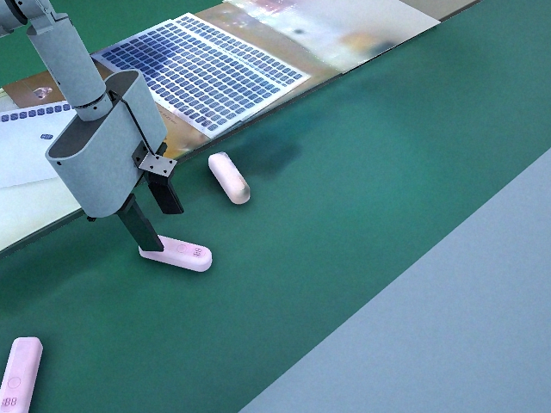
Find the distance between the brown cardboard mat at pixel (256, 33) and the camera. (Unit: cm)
113.3 centimeters
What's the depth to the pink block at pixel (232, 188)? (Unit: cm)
83.2 centimeters
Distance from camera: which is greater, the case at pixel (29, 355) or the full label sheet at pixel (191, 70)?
the full label sheet
